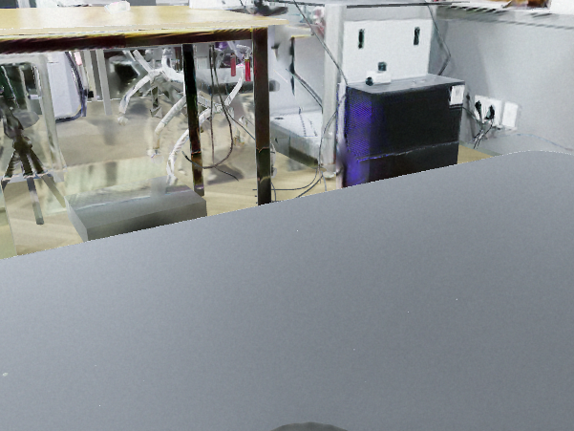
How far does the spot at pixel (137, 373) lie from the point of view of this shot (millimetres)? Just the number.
257
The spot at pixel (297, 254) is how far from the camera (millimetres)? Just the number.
364
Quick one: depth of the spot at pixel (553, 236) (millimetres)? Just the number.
387
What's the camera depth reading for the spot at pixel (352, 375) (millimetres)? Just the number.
254
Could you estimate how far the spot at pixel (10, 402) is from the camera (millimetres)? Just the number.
240
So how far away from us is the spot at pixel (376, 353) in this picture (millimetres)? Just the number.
268
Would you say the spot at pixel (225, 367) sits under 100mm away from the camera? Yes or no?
no
